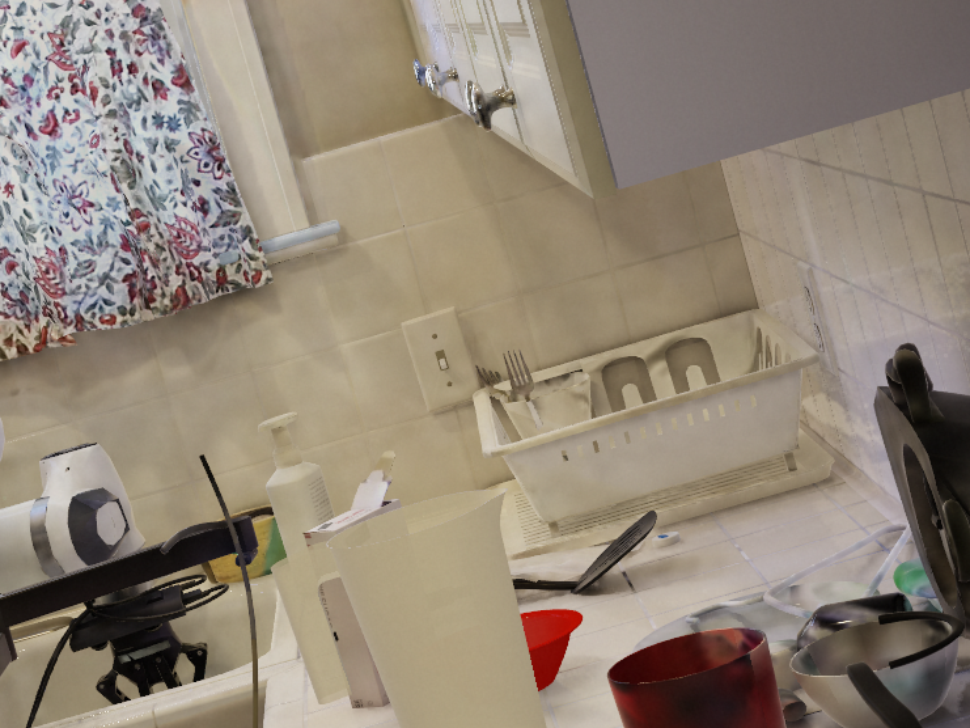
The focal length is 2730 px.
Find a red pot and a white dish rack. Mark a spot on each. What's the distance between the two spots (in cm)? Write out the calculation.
Red pot: pixel (690, 677), depth ≈ 194.4 cm
White dish rack: pixel (695, 430), depth ≈ 286.1 cm
Gap across the image ≈ 22.6 cm
Depth gap = 286.1 - 194.4 = 91.7 cm
Distance = √(gap across the image² + depth gap²) = √(22.6² + 91.7²) = 94.4 cm
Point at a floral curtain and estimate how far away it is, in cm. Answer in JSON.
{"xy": [121, 126], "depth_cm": 314.3}
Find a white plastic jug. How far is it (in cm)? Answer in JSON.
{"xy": [473, 697], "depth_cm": 211.1}
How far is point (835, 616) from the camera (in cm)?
207.2
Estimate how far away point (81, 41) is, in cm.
314.2
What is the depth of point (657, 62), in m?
1.302
